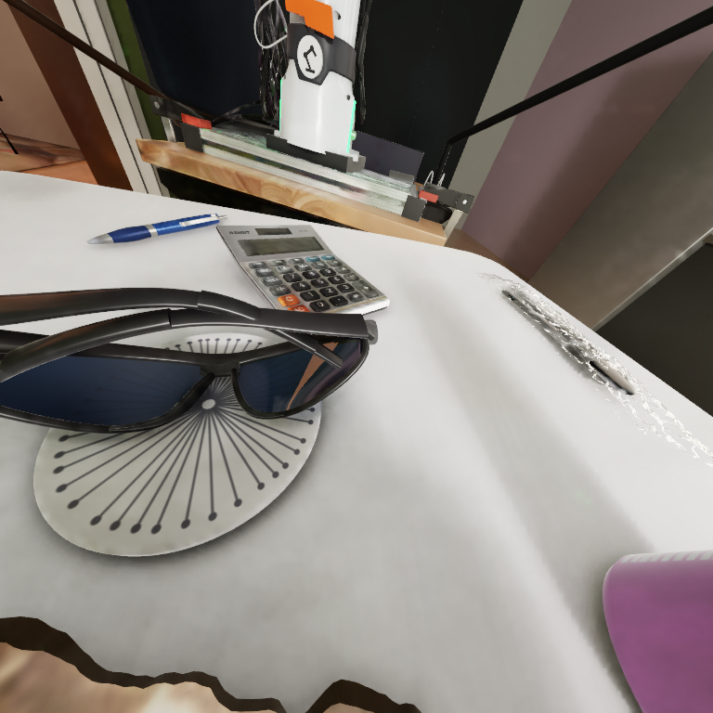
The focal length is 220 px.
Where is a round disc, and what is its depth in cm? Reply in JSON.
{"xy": [223, 476], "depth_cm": 8.4}
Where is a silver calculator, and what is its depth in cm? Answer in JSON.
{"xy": [265, 253], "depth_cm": 19.9}
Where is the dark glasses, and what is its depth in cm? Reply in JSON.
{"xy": [76, 389], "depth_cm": 8.3}
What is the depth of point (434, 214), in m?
0.494
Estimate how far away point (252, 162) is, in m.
0.447
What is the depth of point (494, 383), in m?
0.166
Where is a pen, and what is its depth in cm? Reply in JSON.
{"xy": [112, 238], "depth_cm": 19.0}
